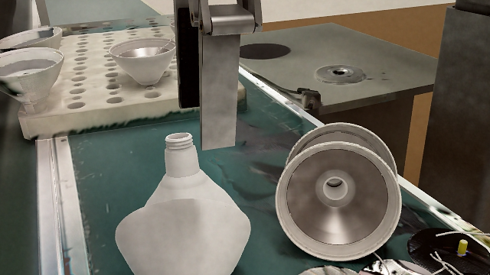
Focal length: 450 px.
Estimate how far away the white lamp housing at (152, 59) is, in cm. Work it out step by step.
Real size ~ 9.2 cm
Opposite edges: (118, 65), (172, 57)
Apparent size = sqrt((172 - 118)**2 + (65 - 57)**2) = 55 px
Distance from the camera = focal length * real size / apparent size = 450 * 9.2 / 55 = 75.3 cm
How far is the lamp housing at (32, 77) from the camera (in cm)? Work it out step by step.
Real size ~ 11.3 cm
Opposite edges: (32, 47), (32, 114)
Apparent size = 114 - 47 = 67 px
Distance from the camera = focal length * real size / apparent size = 450 * 11.3 / 67 = 75.9 cm
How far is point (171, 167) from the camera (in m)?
0.445
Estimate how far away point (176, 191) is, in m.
0.440
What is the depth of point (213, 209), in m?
0.363
